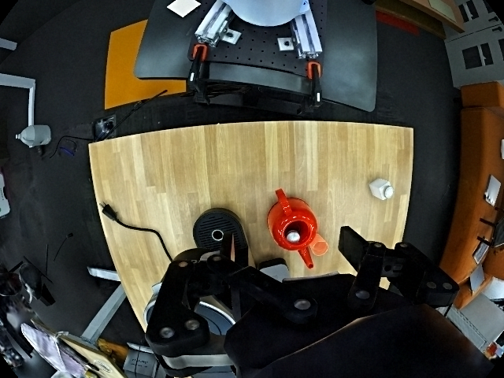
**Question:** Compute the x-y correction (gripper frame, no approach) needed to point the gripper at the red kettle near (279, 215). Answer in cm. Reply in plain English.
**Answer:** To line the gripper up with the red kettle near (279, 215) in its own frame, it should move 4 centimetres right and 7 centimetres down.

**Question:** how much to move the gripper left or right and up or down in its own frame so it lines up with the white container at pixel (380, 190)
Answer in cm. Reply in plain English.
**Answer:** To center the white container at pixel (380, 190) on the tool axis, the gripper moves 29 centimetres right and 2 centimetres down.

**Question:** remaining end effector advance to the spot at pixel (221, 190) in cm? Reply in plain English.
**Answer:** Around 31 centimetres forward.

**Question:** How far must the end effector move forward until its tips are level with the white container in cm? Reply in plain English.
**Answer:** Something like 25 centimetres.

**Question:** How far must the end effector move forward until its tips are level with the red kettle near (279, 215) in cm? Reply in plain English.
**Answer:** I'd say 24 centimetres.

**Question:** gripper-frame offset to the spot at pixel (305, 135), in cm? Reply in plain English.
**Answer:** Using the gripper's own axes, the move from the fingertips to the spot at pixel (305, 135) is 10 centimetres right, 10 centimetres up and 30 centimetres forward.

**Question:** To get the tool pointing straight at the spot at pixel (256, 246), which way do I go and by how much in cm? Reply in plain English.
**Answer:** Needs 1 centimetre left and 17 centimetres down to point at the spot at pixel (256, 246).

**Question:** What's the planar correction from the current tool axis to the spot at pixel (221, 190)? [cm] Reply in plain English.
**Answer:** The in-plane displacement from the gripper axis to the spot at pixel (221, 190) amounts to 9 centimetres left and 3 centimetres down.

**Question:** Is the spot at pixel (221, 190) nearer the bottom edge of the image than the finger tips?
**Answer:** No.

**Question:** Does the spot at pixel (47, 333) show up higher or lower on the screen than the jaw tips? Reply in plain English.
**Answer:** The spot at pixel (47, 333) is lower in the image.

